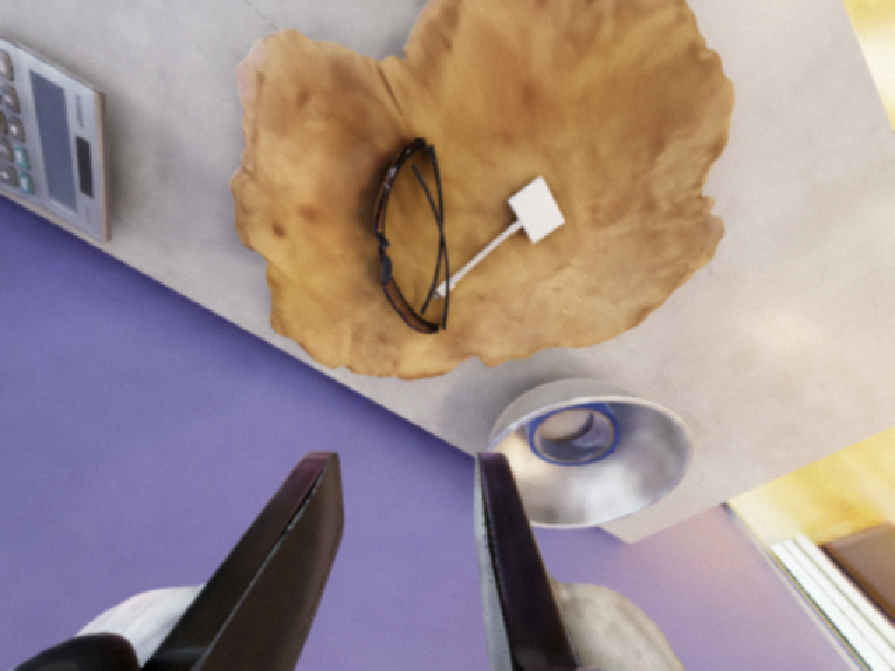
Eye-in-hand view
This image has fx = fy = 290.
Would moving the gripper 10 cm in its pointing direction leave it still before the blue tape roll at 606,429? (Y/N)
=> Y
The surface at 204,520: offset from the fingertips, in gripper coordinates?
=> left: 15.1 cm, down: 10.9 cm, forward: 10.8 cm
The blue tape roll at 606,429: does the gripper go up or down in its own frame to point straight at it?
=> down
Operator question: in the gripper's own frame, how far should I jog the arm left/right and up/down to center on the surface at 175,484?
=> left: 17.4 cm, down: 8.7 cm
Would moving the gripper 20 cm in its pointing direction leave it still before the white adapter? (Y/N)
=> N
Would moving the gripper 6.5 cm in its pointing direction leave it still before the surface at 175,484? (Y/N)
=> Y
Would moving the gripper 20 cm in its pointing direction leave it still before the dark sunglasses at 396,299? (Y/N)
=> N
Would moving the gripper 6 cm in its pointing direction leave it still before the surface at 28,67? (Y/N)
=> Y
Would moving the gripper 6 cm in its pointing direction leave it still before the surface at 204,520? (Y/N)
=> Y
